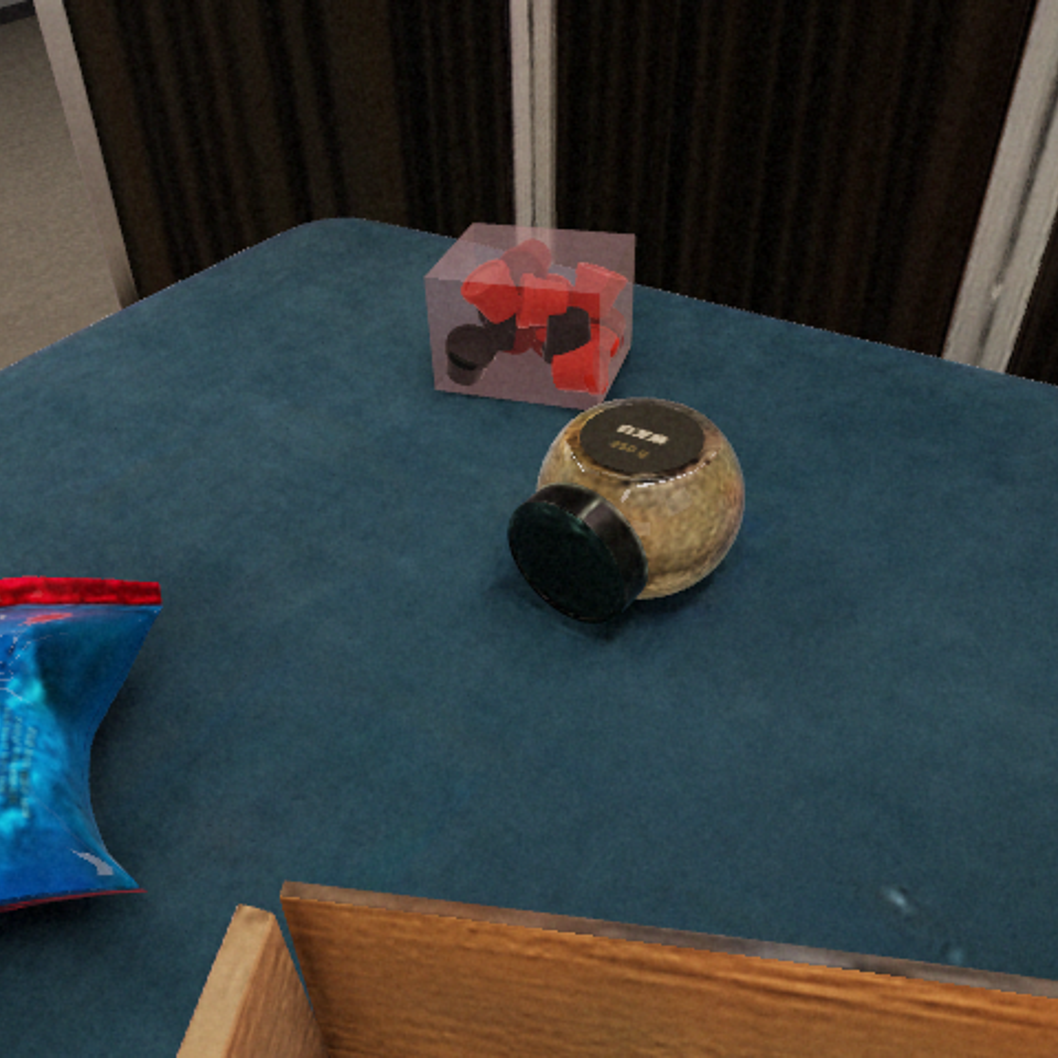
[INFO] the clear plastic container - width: 5.2 in
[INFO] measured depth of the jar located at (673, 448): 17.8 in
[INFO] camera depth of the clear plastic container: 22.4 in
